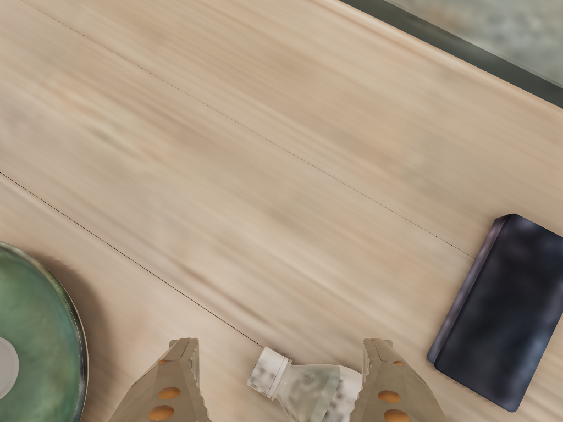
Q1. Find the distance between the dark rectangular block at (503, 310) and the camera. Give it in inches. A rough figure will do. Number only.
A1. 11

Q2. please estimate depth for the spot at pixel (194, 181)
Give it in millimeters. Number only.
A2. 342

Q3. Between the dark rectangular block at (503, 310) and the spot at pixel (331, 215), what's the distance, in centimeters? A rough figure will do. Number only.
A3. 14

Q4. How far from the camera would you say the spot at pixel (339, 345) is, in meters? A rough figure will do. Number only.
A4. 0.31

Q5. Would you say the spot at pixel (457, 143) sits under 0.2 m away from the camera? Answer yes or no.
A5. No

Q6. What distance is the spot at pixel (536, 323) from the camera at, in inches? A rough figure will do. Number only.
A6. 11

